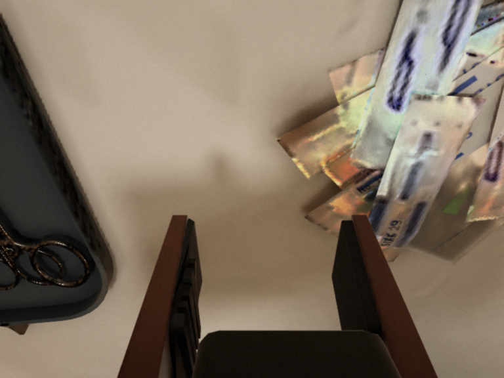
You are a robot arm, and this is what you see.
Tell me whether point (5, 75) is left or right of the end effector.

Pretty sure it's left.

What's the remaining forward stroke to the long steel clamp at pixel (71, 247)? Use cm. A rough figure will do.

Around 4 cm forward.

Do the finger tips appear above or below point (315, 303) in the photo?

The finger tips appear above point (315, 303) in the photo.

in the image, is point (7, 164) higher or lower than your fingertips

In the image, point (7, 164) appears higher than the fingertips.

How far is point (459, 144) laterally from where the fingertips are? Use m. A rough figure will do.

Maybe 0.07 m right.

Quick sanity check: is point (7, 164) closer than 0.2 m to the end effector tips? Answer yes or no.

yes

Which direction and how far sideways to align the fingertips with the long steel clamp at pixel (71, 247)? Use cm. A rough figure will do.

Around 9 cm left.

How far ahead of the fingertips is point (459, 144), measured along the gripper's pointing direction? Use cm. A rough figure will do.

Close to 4 cm.

